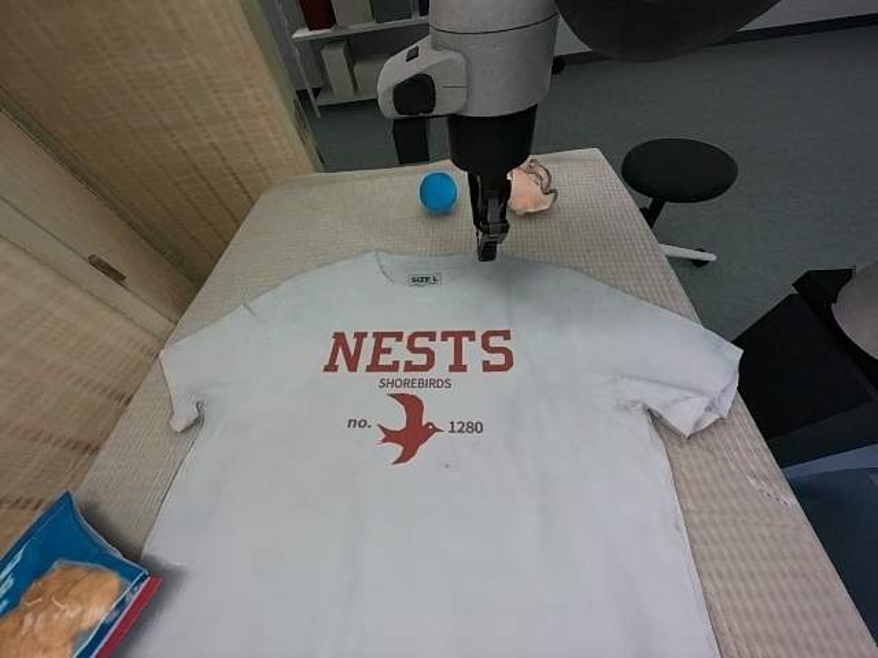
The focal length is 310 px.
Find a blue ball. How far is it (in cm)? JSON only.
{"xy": [442, 198], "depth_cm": 51.1}
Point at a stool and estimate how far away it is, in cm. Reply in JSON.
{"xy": [649, 163], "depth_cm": 105.3}
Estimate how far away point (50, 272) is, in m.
0.343
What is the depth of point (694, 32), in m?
0.119
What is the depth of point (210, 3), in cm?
50.2
